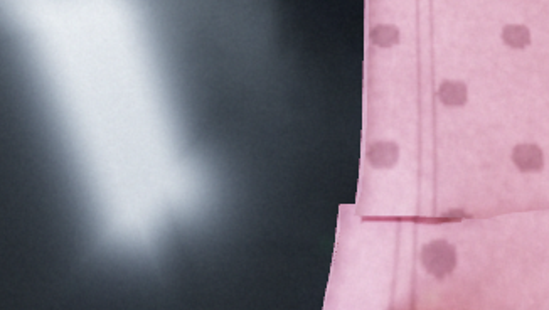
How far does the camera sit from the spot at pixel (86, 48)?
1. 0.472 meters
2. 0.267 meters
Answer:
1.
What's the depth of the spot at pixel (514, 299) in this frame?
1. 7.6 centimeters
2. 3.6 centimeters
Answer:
1.
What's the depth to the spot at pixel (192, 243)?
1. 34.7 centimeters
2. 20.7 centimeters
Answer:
1.
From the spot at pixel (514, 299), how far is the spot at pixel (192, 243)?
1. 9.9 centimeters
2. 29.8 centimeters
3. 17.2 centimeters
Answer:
2.
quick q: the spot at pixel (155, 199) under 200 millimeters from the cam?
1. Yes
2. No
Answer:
2.
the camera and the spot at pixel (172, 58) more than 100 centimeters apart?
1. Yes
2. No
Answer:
2.
